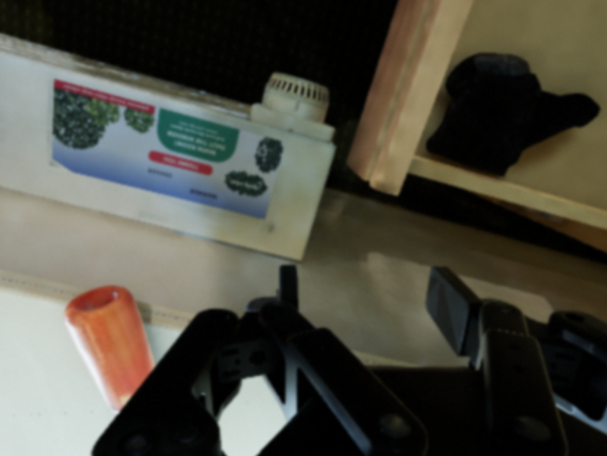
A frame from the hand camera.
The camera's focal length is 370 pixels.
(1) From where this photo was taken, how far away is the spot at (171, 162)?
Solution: Its depth is about 34.3 cm.
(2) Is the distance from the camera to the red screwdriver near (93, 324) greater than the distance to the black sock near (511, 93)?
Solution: no
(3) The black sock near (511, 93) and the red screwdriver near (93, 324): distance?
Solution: It's about 37.3 cm.
